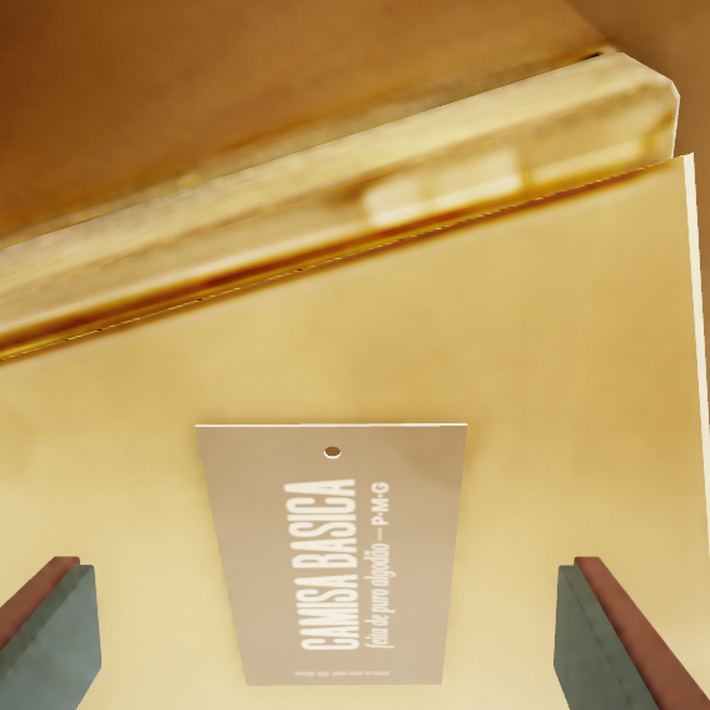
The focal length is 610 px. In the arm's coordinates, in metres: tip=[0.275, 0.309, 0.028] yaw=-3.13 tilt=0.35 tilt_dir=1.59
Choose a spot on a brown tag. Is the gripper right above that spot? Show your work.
Brown tag: pixel (332, 609)
Spot straight below the gripper: (335, 524)
Offset right in the picture ≈ -0.001 m
Offset up in the picture ≈ -0.029 m
Picture right, in the arm's axes = (cos(yaw), sin(yaw)) = (cos(-3.13), sin(-3.13)) = (-1.000, -0.012)
Picture up, in the arm's axes = (-sin(yaw), cos(yaw)) = (0.012, -1.000)
Move = offset right × picture right + offset up × picture up = -0.001 × (-1.000, -0.012) + (-0.029) × (0.012, -1.000) = (0.001, 0.029) m
Target = tip + move = (0.275, 0.309) + (0.001, 0.029) = (0.276, 0.338) m
Length of the move = √(0.001² + 0.029²) = 0.029 m
Lined up (within 0.02 m)? 0.029 ≥ 0.02, so no
